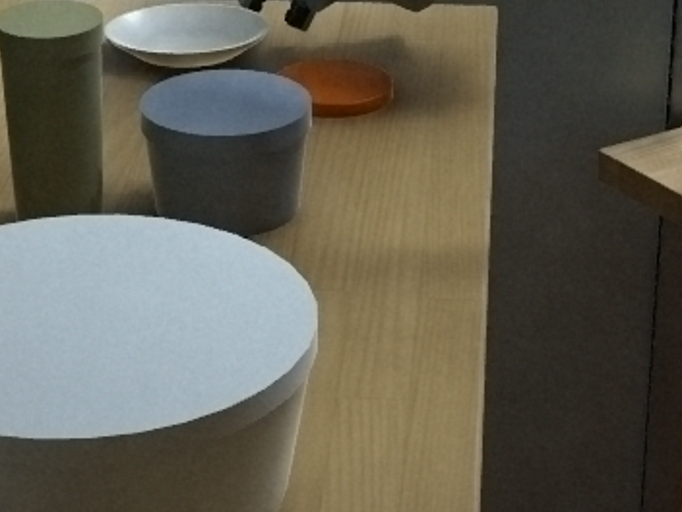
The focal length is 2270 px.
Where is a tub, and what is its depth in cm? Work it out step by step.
Position in the image: (59, 78)
Opposite edges: (5, 111), (102, 111)
Span in the image = 102 - 5 = 97 px
Actual span: about 5.7 cm
Distance from the camera = focal length * actual span / span in the image = 2270 * 5.7 / 97 = 133.4 cm
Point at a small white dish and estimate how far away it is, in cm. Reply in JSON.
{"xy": [200, 28], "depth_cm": 166.4}
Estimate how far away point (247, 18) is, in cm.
165.5
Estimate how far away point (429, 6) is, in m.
1.719
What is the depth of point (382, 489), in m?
1.104
